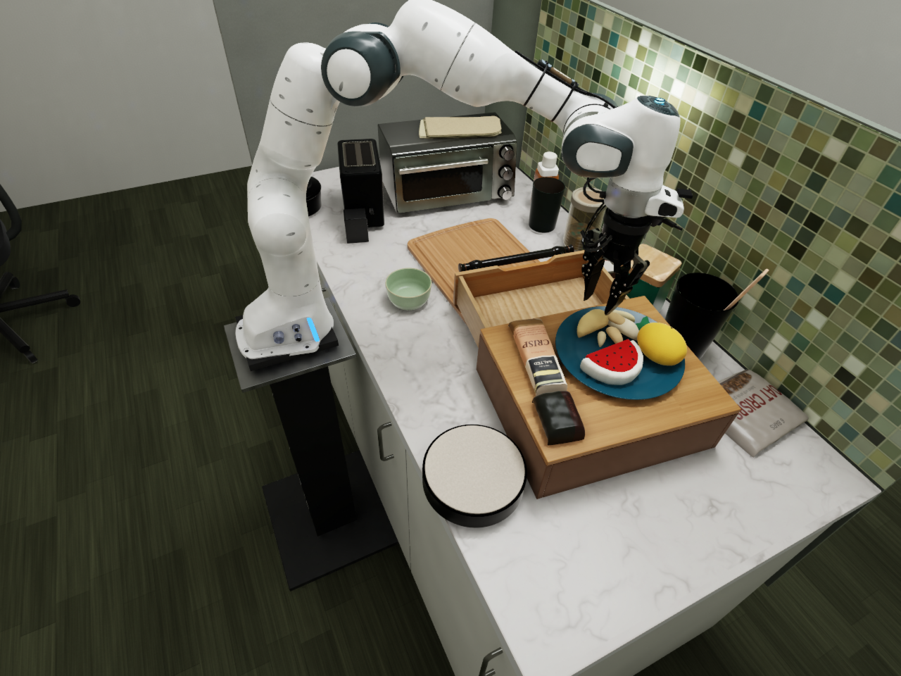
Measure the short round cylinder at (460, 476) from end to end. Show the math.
Physical size: about 19.0 cm
Edges: (422, 476), (527, 476)
Size in the image = 527 - 422 = 105 px
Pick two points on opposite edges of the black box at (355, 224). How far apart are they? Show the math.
Physical size: about 9.5 cm
Edges: (354, 208), (357, 242)
Size in the image = sqrt((357 - 354)^2 + (242 - 208)^2) = 34 px
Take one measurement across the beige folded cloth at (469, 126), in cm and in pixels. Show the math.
Physical size: about 24.5 cm
Edges: (419, 127), (501, 126)
Size in the image = sqrt((501 - 419)^2 + (127 - 126)^2) = 82 px
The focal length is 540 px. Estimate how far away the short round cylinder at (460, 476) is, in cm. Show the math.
Depth = focal length * physical size / size in the image = 540 * 19.0 / 105 = 97.7 cm
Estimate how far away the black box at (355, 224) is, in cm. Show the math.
Depth = focal length * physical size / size in the image = 540 * 9.5 / 34 = 150.9 cm
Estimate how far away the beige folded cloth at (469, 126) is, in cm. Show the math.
Depth = focal length * physical size / size in the image = 540 * 24.5 / 82 = 161.3 cm
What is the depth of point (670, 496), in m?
1.028
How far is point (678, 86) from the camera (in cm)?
120.3
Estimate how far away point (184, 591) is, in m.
1.730
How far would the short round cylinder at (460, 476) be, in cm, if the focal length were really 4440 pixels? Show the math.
Depth = focal length * physical size / size in the image = 4440 * 19.0 / 105 = 803.4 cm
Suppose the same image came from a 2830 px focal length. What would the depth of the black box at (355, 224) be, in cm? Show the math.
Depth = focal length * physical size / size in the image = 2830 * 9.5 / 34 = 790.7 cm
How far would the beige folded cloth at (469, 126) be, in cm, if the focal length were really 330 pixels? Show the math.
Depth = focal length * physical size / size in the image = 330 * 24.5 / 82 = 98.6 cm
